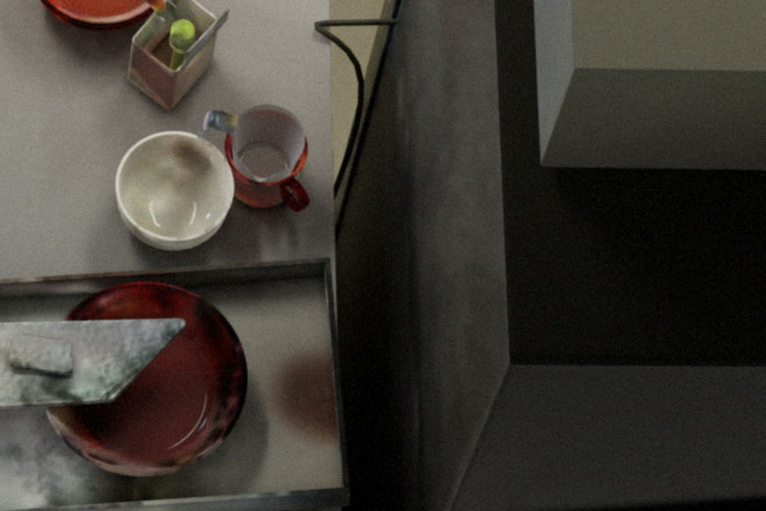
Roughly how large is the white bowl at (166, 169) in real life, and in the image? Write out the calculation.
Physical size: about 13.0 cm
Edge pixels: (174, 131), (174, 250)
Size in pixels = 250 - 131 = 119 px
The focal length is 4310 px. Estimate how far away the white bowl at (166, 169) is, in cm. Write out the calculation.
Distance = focal length * physical size / size in pixels = 4310 * 13.0 / 119 = 470.8 cm
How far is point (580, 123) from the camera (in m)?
3.776
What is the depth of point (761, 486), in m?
4.168
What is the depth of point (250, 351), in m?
4.549
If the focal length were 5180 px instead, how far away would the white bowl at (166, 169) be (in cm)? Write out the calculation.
Distance = focal length * physical size / size in pixels = 5180 * 13.0 / 119 = 565.9 cm
